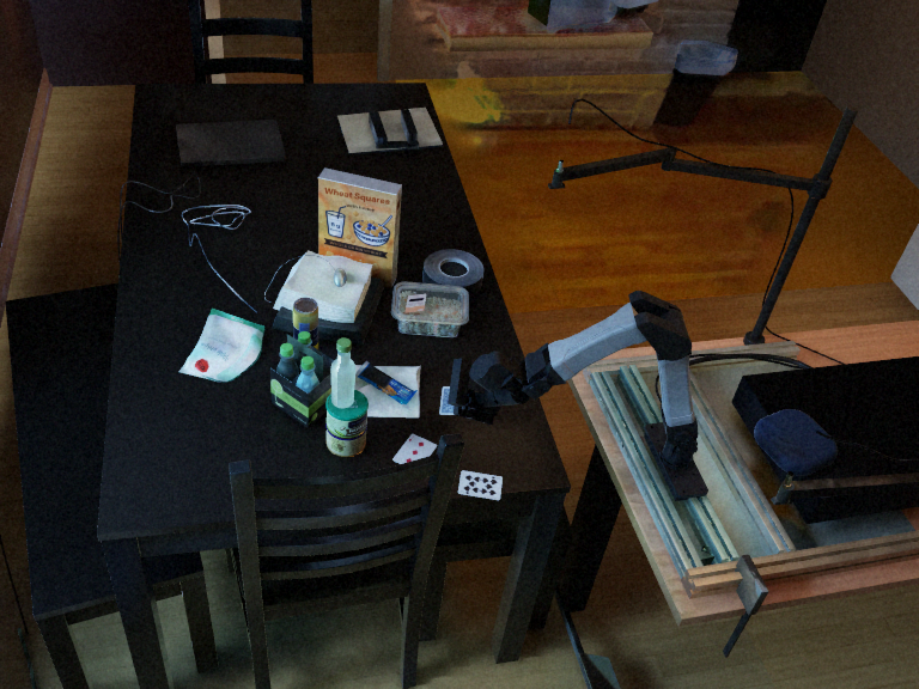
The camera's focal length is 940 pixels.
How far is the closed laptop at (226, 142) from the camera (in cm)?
272.8
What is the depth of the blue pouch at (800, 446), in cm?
191.8
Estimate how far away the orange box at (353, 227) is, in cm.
233.3
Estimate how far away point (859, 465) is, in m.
1.961
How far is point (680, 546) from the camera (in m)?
1.872
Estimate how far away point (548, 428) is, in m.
2.094
